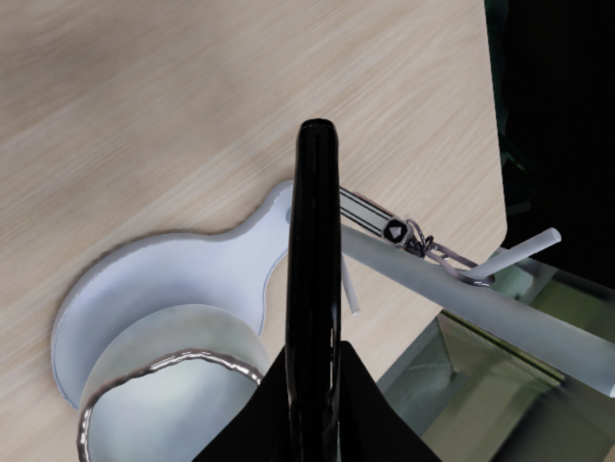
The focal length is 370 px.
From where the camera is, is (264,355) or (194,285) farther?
(194,285)

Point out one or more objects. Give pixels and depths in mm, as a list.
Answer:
- key fob keychain [380,219]: 249 mm

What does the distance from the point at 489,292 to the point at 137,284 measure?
23.5 centimetres

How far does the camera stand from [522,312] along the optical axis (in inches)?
7.03

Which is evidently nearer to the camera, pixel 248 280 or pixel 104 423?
pixel 104 423

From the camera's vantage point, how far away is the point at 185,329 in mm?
235

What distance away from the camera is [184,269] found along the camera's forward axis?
293 millimetres

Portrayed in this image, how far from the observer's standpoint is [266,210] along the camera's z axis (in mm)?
320

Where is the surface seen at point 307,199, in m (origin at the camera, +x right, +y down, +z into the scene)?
(0.000, -0.008, 0.093)

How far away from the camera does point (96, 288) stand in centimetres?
26.0

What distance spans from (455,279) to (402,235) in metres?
0.045

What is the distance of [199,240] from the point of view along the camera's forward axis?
290mm

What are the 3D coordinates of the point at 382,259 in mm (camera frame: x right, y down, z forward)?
(49, 18, 243)

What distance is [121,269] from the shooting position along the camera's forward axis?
265 mm

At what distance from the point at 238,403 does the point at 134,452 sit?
0.270 ft

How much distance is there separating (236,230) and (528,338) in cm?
22.4

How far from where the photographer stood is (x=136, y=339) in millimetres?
231

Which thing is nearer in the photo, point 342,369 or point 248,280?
point 342,369
